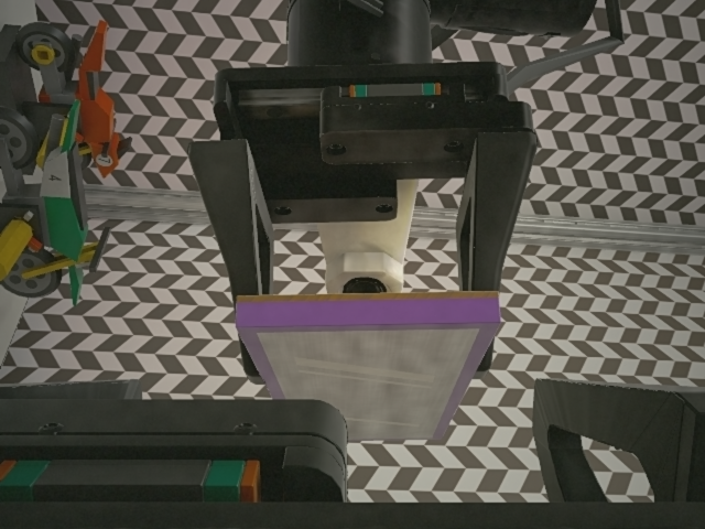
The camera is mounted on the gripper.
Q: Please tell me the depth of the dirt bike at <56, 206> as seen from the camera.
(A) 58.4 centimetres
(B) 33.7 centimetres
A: A
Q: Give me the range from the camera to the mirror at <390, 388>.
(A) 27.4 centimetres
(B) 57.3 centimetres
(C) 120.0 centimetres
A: A
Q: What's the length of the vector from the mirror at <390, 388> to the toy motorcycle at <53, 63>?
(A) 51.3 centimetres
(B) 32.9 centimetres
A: A
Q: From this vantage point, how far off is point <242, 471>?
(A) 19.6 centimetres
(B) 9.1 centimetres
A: B
